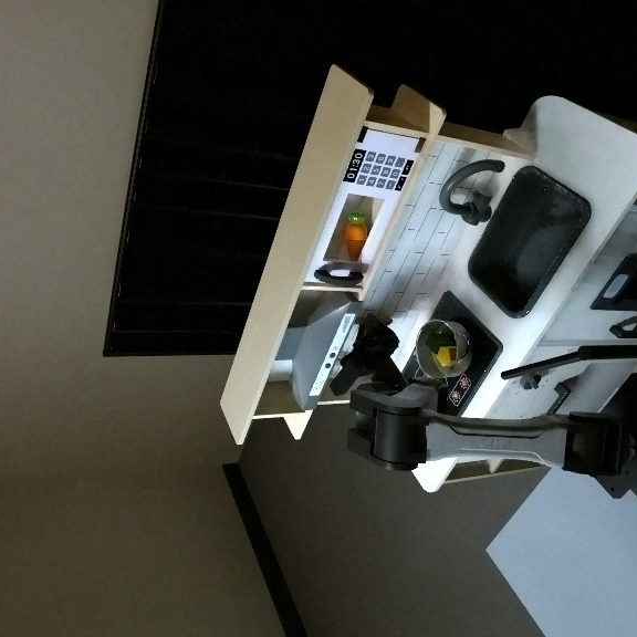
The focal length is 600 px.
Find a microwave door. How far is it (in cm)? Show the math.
Position in the image: (373, 208)
Edges: (336, 285), (393, 132)
Size in pixels = √((393 - 336)² + (285 - 132)²) = 163 px
True size ≈ 25.7 cm
Distance from the camera = focal length · true size / size in pixels = 600 · 25.7 / 163 = 94.6 cm
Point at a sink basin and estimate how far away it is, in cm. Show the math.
Position in the image: (515, 283)
Edges: (487, 296), (561, 182)
Size in pixels = √((561 - 487)² + (296 - 182)²) = 136 px
True size ≈ 24.2 cm
Distance from the camera = focal length · true size / size in pixels = 600 · 24.2 / 136 = 106.8 cm
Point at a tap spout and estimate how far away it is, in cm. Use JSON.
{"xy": [452, 209], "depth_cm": 110.9}
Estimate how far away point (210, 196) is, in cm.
180.4
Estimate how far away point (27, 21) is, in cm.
179.8
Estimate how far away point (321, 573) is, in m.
2.720
